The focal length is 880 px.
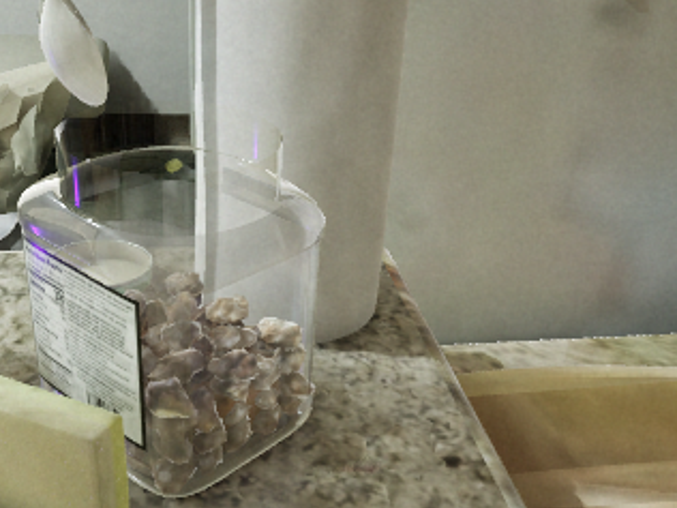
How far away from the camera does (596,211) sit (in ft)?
7.057

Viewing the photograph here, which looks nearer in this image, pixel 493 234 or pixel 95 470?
pixel 95 470

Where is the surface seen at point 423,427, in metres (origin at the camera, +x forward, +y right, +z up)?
(0.512, 0.050, -0.103)

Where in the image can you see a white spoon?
[65, 54]

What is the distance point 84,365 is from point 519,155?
1.719 metres

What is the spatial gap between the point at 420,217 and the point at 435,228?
1.95 inches

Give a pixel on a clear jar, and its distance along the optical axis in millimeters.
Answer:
(174, 191), 387 millimeters

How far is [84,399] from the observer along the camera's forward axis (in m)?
0.449

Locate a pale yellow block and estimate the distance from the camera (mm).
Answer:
[41,461], 399 mm

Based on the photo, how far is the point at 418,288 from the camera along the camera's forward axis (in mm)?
2154

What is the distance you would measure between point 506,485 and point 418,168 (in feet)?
5.162

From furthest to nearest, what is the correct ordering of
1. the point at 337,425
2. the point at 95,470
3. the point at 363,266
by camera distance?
the point at 363,266
the point at 337,425
the point at 95,470

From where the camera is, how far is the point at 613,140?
2072mm

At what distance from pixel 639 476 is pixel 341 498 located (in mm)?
284

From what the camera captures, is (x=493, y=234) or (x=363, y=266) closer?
(x=363, y=266)

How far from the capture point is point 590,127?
6.710 ft

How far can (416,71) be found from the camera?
6.257ft

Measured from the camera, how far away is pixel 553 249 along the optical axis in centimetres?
217.8

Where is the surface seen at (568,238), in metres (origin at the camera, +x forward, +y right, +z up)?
(2.172, 0.573, 0.036)

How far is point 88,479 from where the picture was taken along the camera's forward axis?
1.281 ft
